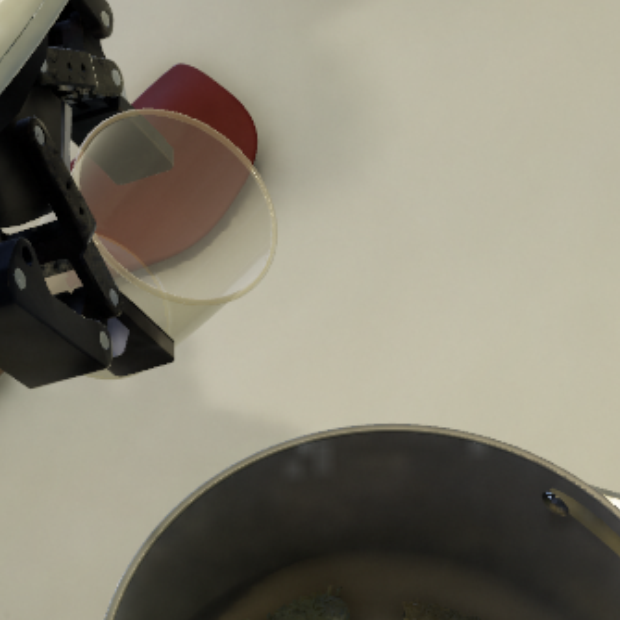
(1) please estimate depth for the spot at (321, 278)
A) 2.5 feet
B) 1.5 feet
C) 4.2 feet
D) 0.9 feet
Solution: C
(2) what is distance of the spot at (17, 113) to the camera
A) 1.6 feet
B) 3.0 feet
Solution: B
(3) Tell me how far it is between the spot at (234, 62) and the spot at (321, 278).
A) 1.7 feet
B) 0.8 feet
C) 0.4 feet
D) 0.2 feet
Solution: C
